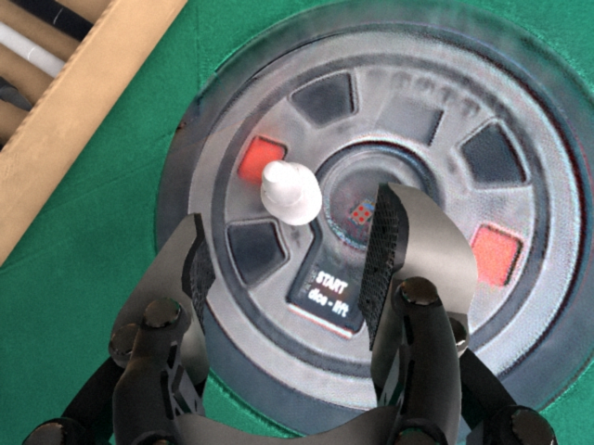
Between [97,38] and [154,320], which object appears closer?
[154,320]

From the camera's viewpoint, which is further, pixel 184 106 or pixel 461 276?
pixel 184 106

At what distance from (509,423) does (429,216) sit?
0.05 m

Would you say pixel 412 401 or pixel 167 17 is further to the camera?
pixel 167 17

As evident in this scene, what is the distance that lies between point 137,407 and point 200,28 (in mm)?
220

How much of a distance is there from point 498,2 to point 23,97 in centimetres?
28.0

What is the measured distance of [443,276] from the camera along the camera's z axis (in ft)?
0.28

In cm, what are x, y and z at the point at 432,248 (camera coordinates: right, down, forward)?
(3.2, 0.6, 8.6)

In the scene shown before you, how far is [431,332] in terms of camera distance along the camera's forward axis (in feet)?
0.23

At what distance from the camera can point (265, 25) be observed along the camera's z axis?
213mm

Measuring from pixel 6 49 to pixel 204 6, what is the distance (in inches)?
5.30

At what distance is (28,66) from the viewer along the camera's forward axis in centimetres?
22.9

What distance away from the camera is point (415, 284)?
0.265 feet

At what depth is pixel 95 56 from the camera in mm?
190

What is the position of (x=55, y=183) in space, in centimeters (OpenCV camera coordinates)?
(-14.4, -2.3, 21.2)

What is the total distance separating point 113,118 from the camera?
217 mm

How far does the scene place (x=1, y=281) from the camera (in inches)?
8.28
